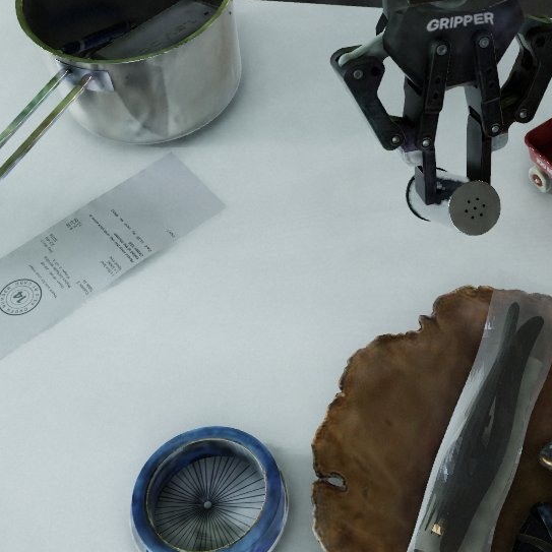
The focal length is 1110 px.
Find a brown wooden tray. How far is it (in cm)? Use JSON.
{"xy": [358, 526], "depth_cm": 66.5}
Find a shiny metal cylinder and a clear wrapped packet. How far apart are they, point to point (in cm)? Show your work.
Shiny metal cylinder: at (465, 209), depth ≈ 64.0 cm
Clear wrapped packet: at (497, 420), depth ≈ 69.6 cm
Offset in the image plane ≈ 13.1 cm
Depth offset = 69.6 − 64.0 = 5.6 cm
Distance = √(offset in the image plane² + depth offset²) = √(13.1² + 5.6²) = 14.2 cm
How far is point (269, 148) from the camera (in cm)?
90.5
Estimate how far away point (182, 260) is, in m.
0.844
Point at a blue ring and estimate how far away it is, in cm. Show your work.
Location: (167, 456)
Edges: (132, 497), (285, 497)
Size in the image = 285 − 132 = 153 px
True size ≈ 9.7 cm
Depth = focal length × true size ÷ size in the image = 1110 × 9.7 ÷ 153 = 70.4 cm
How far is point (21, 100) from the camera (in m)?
0.954
